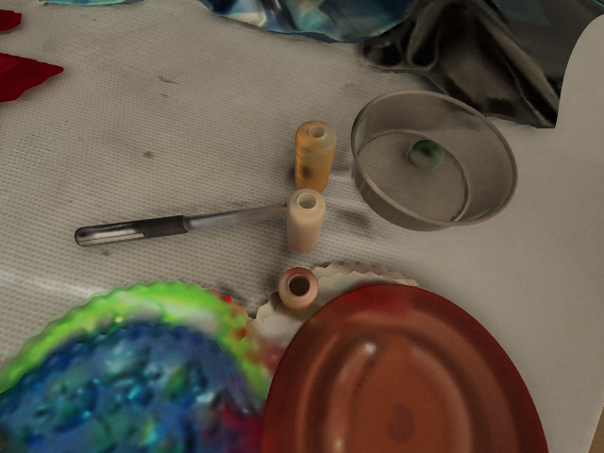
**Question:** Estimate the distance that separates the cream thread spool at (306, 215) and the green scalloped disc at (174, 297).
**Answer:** 4 inches

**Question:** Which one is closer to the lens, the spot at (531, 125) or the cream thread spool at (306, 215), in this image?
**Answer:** the cream thread spool at (306, 215)

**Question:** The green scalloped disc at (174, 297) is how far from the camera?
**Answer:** 6 inches

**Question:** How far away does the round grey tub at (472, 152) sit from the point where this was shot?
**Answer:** 8 inches

